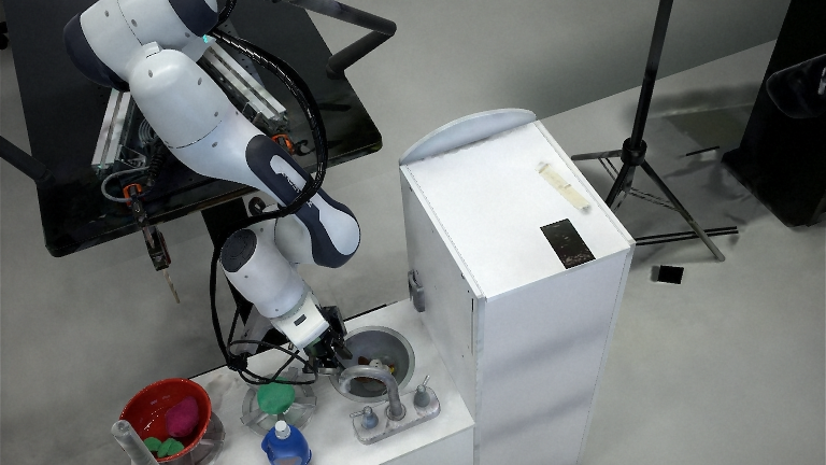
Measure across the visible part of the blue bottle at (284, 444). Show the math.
True size: about 7.5 cm
Endpoints: (261, 444), (307, 444)
Size in pixels = 307 - 261 = 46 px
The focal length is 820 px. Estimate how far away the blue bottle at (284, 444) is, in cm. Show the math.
Distance from the camera = focal length * true size / size in pixels = 820 * 7.5 / 46 = 133.7 cm
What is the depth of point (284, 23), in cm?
172.1
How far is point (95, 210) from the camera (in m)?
1.403
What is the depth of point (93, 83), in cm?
161.2
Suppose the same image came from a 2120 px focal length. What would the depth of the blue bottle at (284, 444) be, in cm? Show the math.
Distance from the camera = focal length * true size / size in pixels = 2120 * 7.5 / 46 = 345.7 cm
